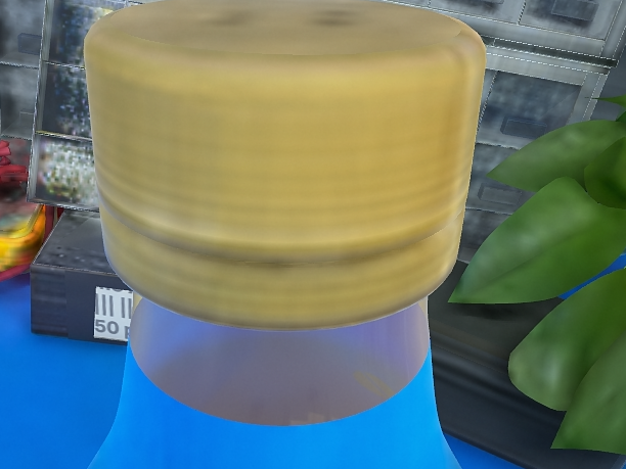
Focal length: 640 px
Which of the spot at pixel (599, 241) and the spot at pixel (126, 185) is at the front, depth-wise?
the spot at pixel (126, 185)
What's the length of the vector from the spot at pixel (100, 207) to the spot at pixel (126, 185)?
around 0.7 centimetres
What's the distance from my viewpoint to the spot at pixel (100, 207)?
around 4.8 centimetres
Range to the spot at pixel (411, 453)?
around 5.5 centimetres
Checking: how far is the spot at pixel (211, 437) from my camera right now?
around 4.9 centimetres
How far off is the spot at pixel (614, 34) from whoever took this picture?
around 43.6 centimetres
